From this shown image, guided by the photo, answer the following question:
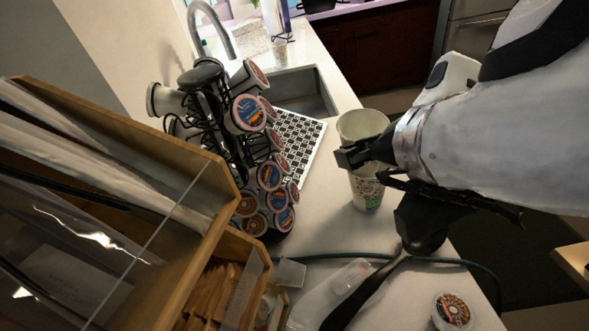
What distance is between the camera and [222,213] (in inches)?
8.99

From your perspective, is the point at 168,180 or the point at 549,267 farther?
the point at 549,267

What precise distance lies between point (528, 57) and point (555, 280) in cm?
151.5

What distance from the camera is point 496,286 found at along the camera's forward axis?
44.0cm

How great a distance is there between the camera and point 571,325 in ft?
3.308

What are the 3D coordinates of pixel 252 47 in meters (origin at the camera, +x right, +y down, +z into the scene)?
(-0.247, -0.701, 1.492)

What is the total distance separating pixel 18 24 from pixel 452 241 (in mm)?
1728

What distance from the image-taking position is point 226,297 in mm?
272

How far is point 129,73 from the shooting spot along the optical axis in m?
0.622

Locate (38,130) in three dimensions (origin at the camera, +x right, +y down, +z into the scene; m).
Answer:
(-0.198, -0.027, 0.196)

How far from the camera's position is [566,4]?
143 millimetres

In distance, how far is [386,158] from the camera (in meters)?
0.306

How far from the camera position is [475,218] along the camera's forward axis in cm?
140.7

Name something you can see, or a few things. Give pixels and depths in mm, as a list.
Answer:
- black spoon (347,306): 379 mm
- coffee pod carousel rack (191,79): 329 mm
- paper-wrapped utensil (39,151): 185 mm
- blue cable (449,260): 416 mm

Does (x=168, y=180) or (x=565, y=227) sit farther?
(x=565, y=227)

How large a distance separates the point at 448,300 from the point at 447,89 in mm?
291

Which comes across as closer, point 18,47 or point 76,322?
point 76,322

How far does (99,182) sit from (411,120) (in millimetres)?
271
